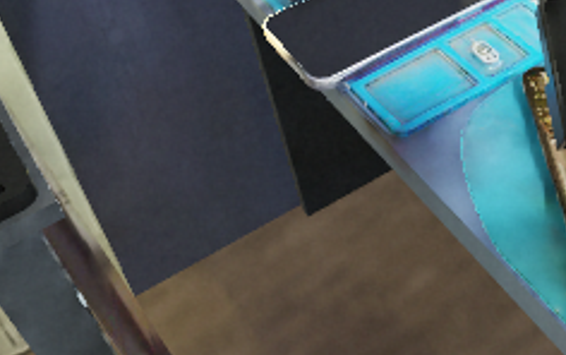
### Taking depth into account, what's the distance between point (368, 70) and point (440, 15)? Answer in meters. Use a full sentence.
Between point (368, 70) and point (440, 15), the distance is 0.051 m.

### I'd like the distance from the camera to the black smartphone near (305, 39). Answer in meters. Use a full sentence.
In camera coordinates, the black smartphone near (305, 39) has a depth of 0.518 m.

### depth from camera for point (1, 190)
Answer in meters. Use a full sentence.
From where the picture was taken, point (1, 190) is about 0.476 m away.

### Depth estimate for point (485, 140), please. Answer in meters. Use a full sentence.
Looking through the camera, point (485, 140) is about 0.454 m away.

### 2 m: is point (322, 188) farther than that from the camera? Answer yes or no.
no

